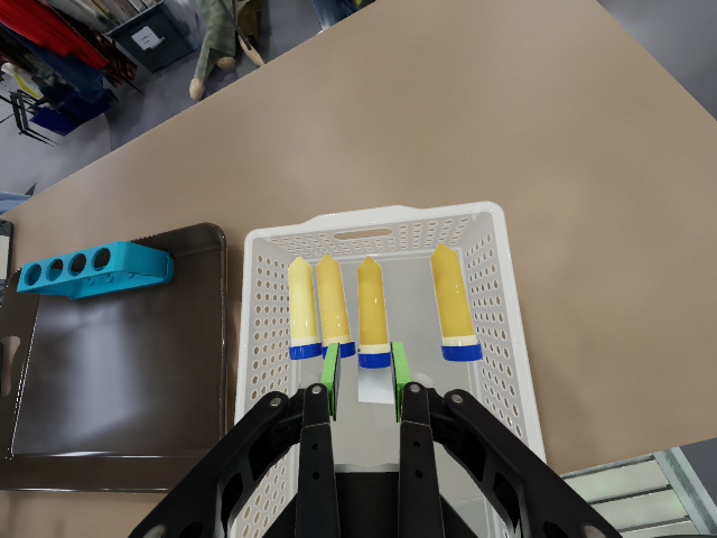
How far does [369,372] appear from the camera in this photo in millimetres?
228

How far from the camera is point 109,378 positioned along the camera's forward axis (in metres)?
0.297

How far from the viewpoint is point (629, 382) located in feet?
0.613

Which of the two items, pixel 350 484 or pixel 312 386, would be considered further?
pixel 312 386

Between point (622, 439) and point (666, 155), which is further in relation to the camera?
point (666, 155)

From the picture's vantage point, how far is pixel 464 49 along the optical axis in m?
0.281

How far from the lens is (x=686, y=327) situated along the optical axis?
18.6 centimetres

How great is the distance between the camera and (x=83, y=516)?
0.271m

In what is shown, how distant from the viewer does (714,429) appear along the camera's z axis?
17.1 centimetres

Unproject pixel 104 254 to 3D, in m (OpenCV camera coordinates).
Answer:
(-0.363, -0.020, 0.319)

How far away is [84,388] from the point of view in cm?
30.3

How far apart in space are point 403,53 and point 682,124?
306 mm

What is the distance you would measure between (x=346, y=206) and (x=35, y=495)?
55.4 cm

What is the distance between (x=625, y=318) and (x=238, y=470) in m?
0.303

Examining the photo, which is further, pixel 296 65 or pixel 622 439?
pixel 296 65

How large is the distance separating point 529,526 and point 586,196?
0.278 metres

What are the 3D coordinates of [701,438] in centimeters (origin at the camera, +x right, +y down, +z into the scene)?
(26.4, 13.1, 17.2)
